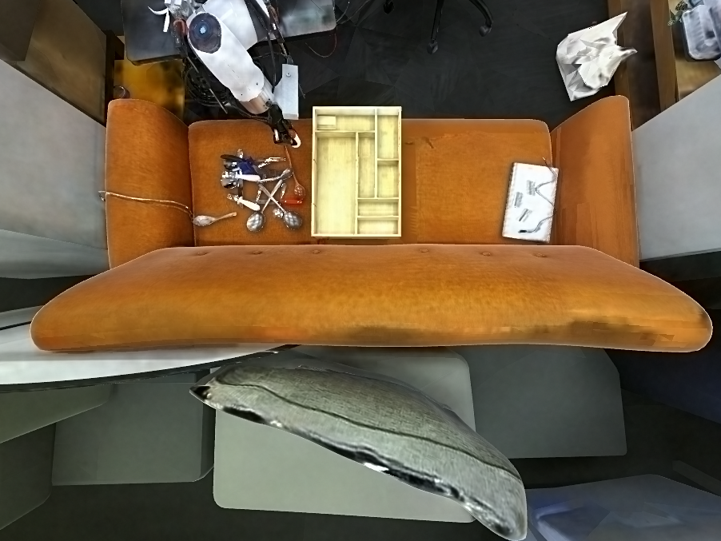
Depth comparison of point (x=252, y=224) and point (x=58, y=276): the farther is point (x=58, y=276).
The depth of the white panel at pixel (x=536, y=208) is 100.1 cm.
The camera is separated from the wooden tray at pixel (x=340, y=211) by 92.8 cm.
